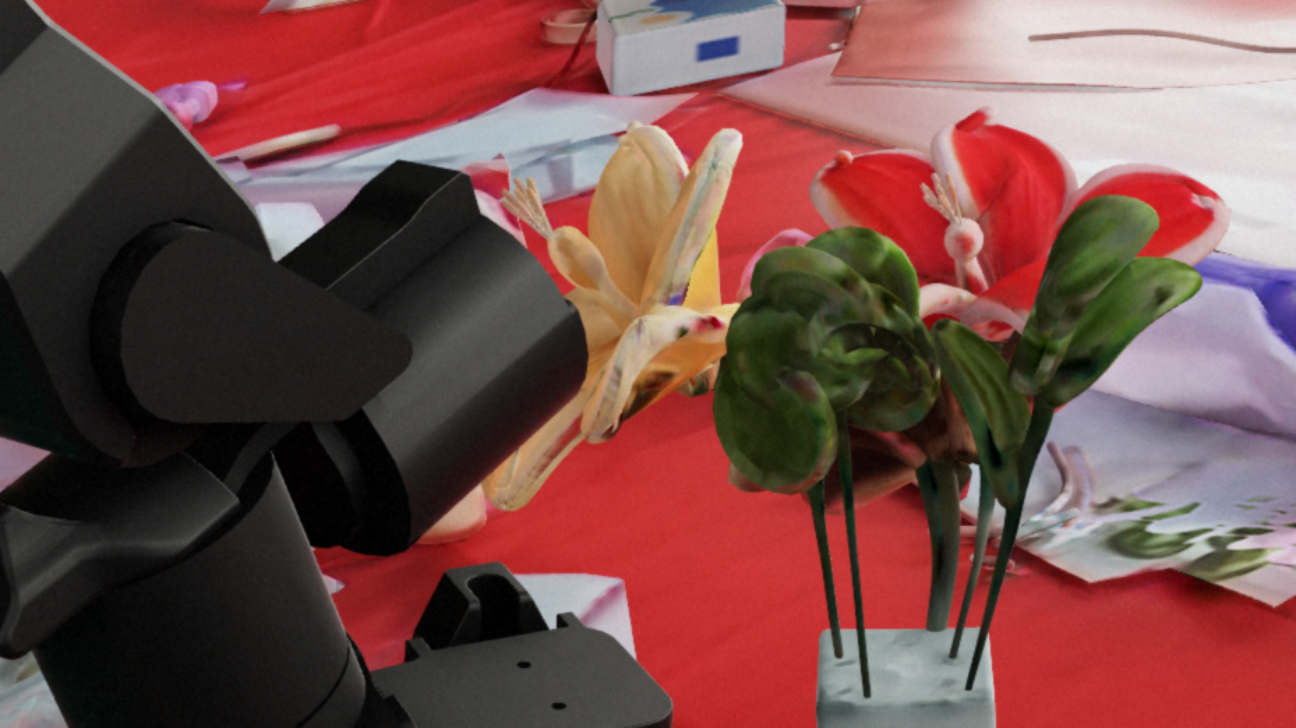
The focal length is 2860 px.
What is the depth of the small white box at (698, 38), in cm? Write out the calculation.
True size ≈ 11.3 cm
Edge pixels: (597, 50), (785, 28)
Size in pixels = sqrt((785 - 597)^2 + (50 - 28)^2) = 189 px
Distance from the camera = focal length * true size / size in pixels = 2860 * 11.3 / 189 = 171.0 cm
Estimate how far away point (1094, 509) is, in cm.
112.1
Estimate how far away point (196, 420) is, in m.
0.515
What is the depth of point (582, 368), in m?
0.623
